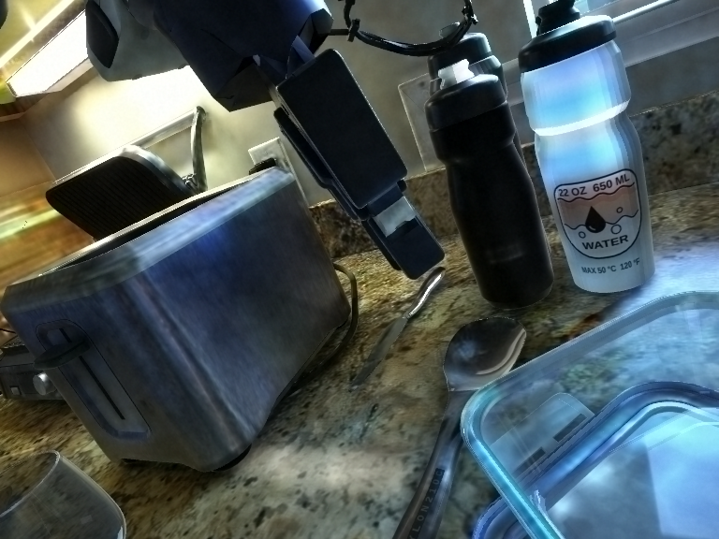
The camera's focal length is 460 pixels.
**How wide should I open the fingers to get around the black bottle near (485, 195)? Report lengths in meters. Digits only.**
0.072

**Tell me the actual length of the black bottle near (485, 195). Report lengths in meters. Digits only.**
0.176

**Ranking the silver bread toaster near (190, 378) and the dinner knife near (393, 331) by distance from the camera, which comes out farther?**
dinner knife

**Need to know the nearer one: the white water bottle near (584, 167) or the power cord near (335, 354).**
white water bottle

